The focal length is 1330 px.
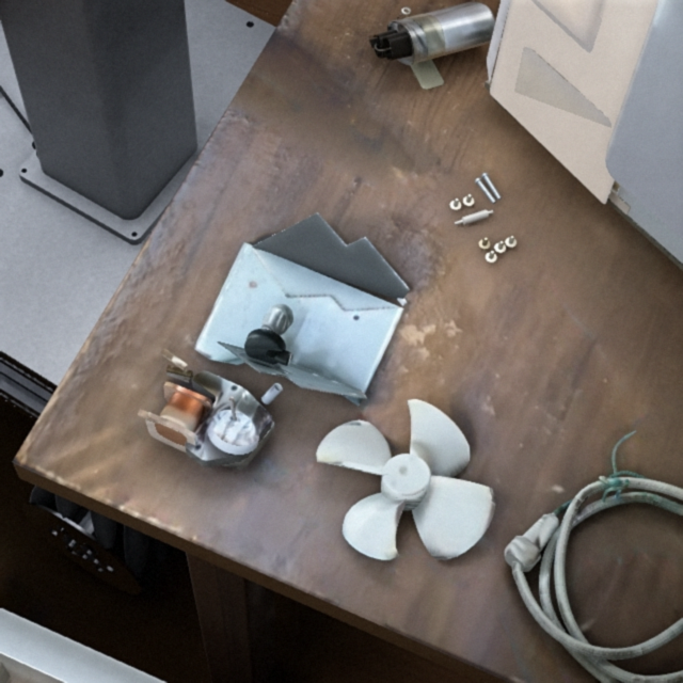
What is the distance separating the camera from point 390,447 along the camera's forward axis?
924mm

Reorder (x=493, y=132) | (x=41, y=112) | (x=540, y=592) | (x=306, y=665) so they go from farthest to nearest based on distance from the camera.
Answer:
(x=306, y=665), (x=41, y=112), (x=493, y=132), (x=540, y=592)

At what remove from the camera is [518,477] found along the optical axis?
36.21 inches

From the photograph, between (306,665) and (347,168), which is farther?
(306,665)

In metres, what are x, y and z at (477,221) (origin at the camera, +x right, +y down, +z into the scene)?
(0.105, -0.092, 1.019)

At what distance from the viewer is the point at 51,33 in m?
1.28

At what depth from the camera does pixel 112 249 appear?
1.52 m

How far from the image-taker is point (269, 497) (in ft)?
2.97

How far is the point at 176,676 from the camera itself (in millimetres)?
1602

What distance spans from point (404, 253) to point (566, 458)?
0.20 metres

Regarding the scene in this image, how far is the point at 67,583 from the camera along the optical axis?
65.00 inches

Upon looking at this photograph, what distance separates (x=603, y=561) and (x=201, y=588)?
48.6cm

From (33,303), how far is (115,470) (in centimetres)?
61.3

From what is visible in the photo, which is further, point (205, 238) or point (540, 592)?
point (205, 238)

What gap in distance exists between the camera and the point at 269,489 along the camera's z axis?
2.981 feet

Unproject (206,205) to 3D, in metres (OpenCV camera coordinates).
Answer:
(-0.104, -0.104, 1.017)

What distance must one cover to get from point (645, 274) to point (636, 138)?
0.460 feet
